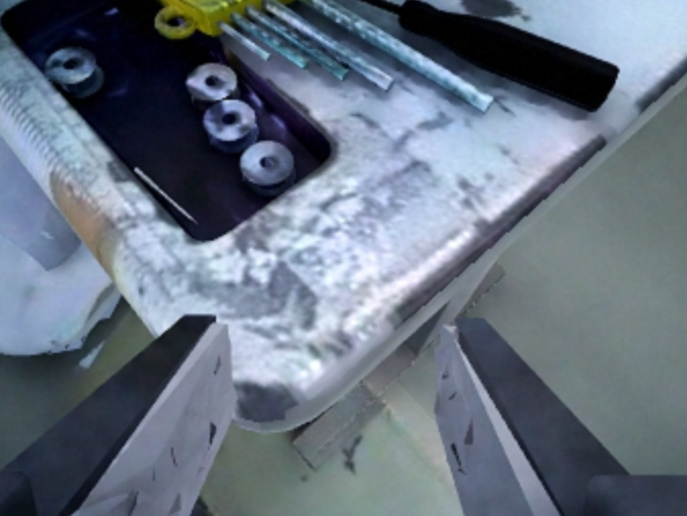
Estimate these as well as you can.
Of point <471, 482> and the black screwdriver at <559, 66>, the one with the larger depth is the black screwdriver at <559, 66>.
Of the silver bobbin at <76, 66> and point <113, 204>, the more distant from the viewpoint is the silver bobbin at <76, 66>.
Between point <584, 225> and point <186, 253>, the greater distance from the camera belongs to point <584, 225>.
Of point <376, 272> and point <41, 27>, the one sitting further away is point <41, 27>.
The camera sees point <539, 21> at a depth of 0.23 m.
